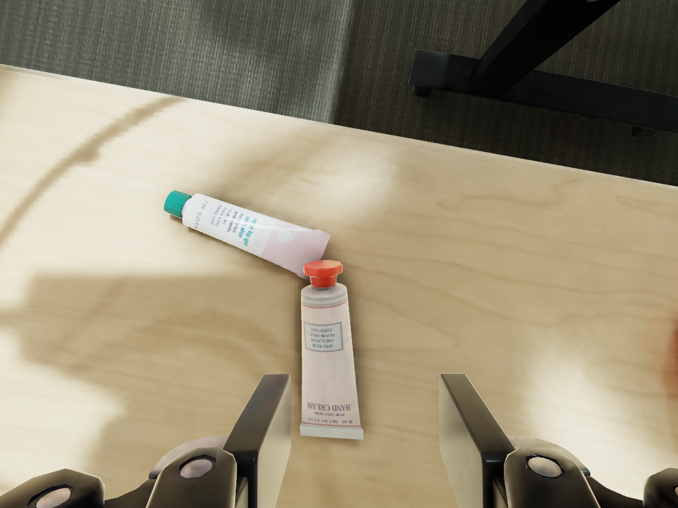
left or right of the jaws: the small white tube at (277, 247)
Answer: Left.
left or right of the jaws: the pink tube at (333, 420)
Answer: Left.
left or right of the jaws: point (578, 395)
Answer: Right.
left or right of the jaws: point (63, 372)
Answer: Left.
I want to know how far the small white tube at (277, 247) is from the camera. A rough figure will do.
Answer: 0.17 meters.
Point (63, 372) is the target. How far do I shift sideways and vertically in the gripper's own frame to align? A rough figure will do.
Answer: 0.14 meters left; 0.02 meters down.
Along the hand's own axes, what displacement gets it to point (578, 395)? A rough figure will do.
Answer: 0.10 meters right; 0.03 meters down; 0.07 meters forward.
